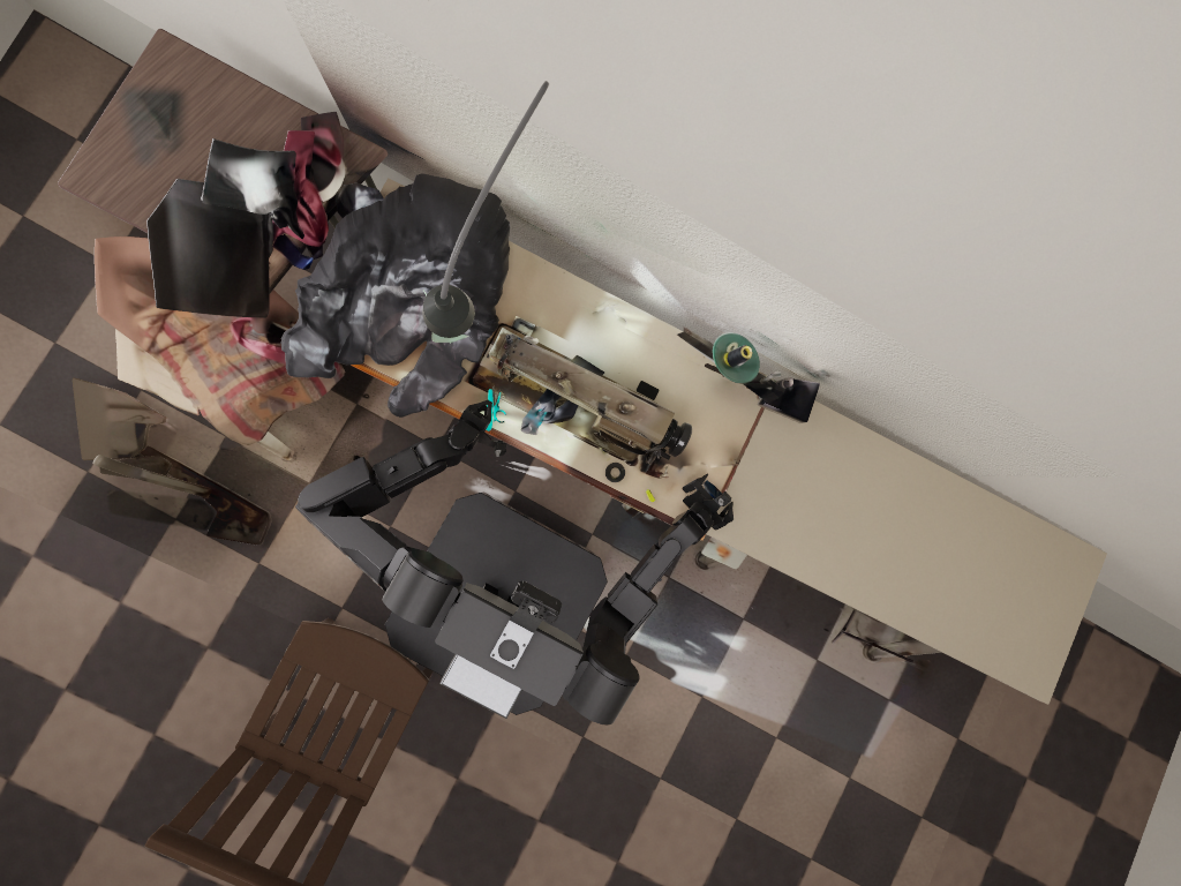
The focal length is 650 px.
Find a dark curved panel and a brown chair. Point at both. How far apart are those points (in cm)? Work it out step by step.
Dark curved panel: at (215, 256), depth ≈ 162.1 cm
Brown chair: at (384, 680), depth ≈ 198.8 cm
Gap across the image ≈ 123.6 cm
Depth gap = 198.8 - 162.1 = 36.7 cm
Straight-line distance = √(gap across the image² + depth gap²) = √(123.6² + 36.7²) = 128.9 cm
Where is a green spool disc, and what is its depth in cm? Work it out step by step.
Location: (730, 338)
Edges: (717, 339), (755, 377)
Span in the image = √((755 - 717)² + (377 - 339)²) = 54 px
Physical span ≈ 14.3 cm
Depth = focal length · physical span / span in the image = 650 · 14.3 / 54 = 172.1 cm
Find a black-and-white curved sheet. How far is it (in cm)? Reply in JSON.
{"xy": [270, 185], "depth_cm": 156.0}
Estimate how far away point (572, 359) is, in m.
1.751
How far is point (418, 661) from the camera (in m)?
2.192
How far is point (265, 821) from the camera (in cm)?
172.9
